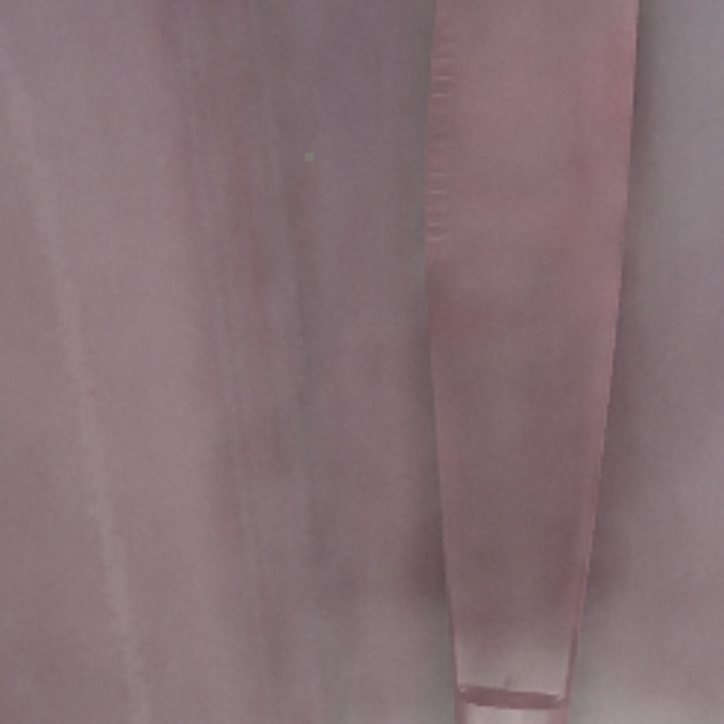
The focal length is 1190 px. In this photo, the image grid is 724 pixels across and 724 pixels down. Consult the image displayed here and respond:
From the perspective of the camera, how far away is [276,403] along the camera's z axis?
4.16 inches

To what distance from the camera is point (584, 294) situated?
9.7 cm

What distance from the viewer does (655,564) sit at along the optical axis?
105 millimetres

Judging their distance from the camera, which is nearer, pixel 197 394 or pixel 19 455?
pixel 19 455

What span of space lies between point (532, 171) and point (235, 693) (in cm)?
5.1

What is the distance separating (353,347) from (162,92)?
0.087 ft

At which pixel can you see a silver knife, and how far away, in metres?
(534, 379), 0.100 metres

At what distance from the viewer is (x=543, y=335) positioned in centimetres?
9.9

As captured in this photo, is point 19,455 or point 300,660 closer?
point 19,455

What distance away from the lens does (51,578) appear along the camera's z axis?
0.256 feet

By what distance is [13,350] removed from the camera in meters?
0.075

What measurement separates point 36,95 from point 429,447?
46 mm

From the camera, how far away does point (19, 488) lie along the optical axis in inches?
2.95

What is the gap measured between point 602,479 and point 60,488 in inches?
1.89

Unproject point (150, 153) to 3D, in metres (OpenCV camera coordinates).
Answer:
(-0.016, -0.016, 0.092)

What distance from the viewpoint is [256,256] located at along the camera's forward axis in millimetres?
102

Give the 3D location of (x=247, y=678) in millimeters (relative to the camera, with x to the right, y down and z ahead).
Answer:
(-10, 28, 106)
